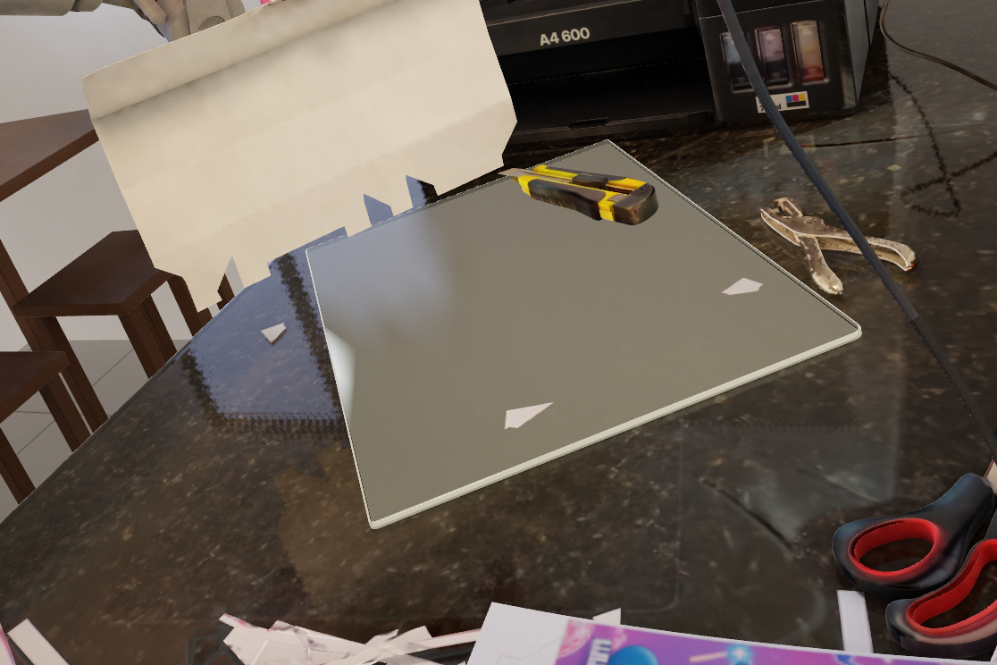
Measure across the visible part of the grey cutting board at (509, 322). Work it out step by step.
Real span ≈ 30.3 cm
Opposite edges: (338, 390), (735, 233)
Span in pixels = √((735 - 338)² + (390 - 233)²) = 427 px
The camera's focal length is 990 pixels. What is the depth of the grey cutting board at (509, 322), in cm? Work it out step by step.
Distance = focal length × real span / span in pixels = 990 × 30.3 / 427 = 70.3 cm
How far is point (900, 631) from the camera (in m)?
0.387
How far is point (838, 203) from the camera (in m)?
0.323
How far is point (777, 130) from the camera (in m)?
0.312
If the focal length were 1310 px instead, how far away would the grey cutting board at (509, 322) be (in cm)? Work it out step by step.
Distance = focal length × real span / span in pixels = 1310 × 30.3 / 427 = 93.0 cm
